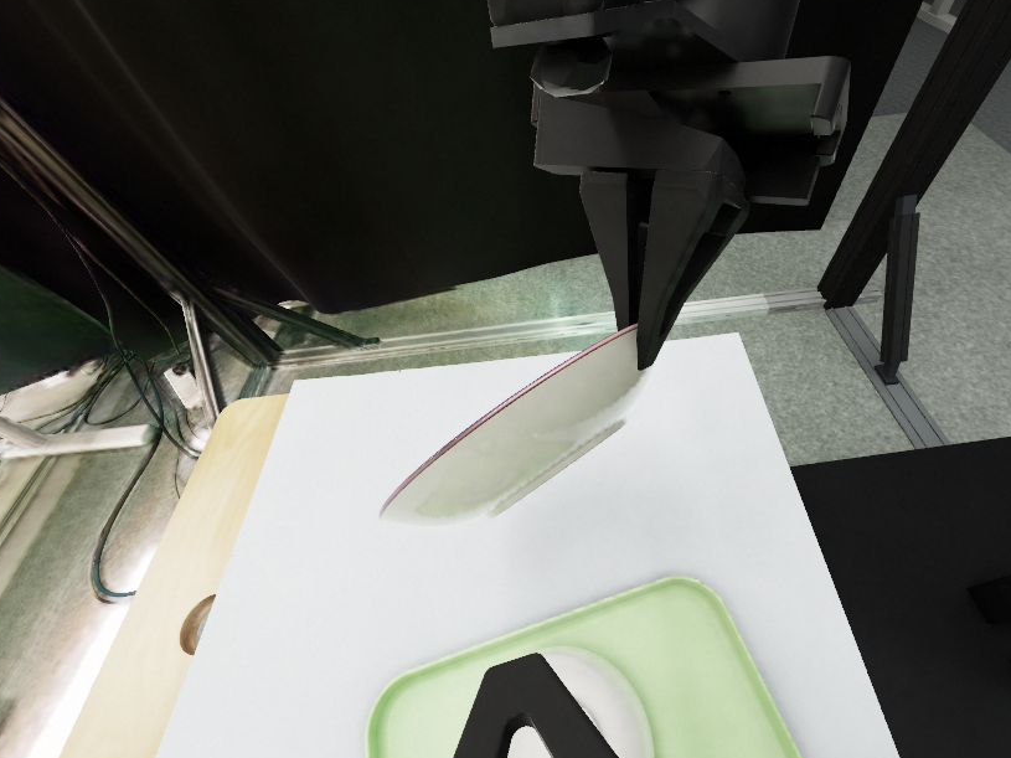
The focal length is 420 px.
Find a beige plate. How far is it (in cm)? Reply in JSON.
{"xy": [536, 448], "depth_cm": 16.9}
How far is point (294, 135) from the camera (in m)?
1.079
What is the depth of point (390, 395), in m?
0.463
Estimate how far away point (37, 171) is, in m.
0.863
